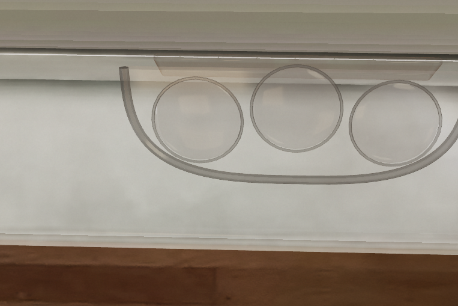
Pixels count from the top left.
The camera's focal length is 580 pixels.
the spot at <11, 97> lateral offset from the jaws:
left: 5 centimetres
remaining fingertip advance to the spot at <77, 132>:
2 centimetres
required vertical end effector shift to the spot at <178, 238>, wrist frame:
down: 2 centimetres
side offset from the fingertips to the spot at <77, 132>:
left: 4 centimetres
